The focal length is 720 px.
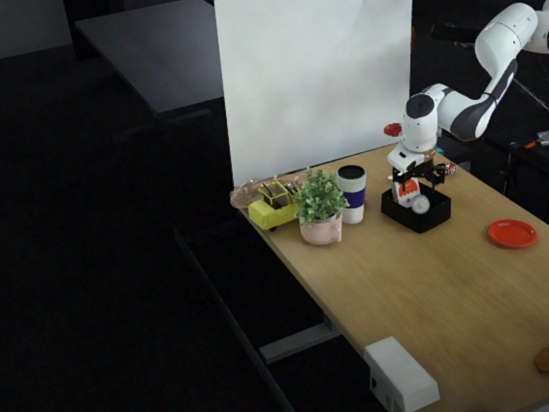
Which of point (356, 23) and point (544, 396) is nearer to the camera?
point (544, 396)

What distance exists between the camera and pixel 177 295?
3045 millimetres

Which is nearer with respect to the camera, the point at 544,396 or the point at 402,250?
the point at 544,396

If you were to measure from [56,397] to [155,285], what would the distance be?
68.2 cm

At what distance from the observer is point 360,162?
8.113 ft

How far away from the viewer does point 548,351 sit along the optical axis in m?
1.632

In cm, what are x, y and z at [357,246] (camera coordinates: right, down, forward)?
(23.7, 11.6, 205.1)

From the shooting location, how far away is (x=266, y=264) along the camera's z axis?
318.8 cm

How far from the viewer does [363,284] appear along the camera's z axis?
1.904 m

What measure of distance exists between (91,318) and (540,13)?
6.713ft

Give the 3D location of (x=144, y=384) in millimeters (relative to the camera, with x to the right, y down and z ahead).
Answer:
(-475, 650, 2618)

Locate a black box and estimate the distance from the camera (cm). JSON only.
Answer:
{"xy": [439, 201], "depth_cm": 215.4}

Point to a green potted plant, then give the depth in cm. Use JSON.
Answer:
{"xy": [314, 209], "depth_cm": 199.0}

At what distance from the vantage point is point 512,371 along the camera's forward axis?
1604 millimetres

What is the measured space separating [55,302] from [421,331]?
72.80 inches

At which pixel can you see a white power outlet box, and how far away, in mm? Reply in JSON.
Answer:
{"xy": [411, 384], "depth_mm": 1530}

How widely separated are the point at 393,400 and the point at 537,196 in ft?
7.378

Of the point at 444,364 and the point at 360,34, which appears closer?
the point at 444,364

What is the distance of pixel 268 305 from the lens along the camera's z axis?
115.90 inches

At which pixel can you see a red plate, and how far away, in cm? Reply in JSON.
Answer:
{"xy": [500, 231], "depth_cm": 206.0}

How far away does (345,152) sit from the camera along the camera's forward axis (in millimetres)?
2582
